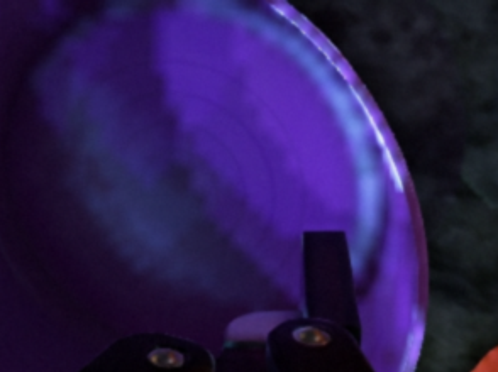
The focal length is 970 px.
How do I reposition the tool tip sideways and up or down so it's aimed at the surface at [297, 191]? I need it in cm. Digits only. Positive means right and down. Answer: [-2.1, -0.2]
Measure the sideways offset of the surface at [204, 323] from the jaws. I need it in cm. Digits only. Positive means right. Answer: -4.3
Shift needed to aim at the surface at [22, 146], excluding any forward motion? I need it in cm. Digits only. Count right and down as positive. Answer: [-8.4, -0.8]
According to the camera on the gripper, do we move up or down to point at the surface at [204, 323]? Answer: down
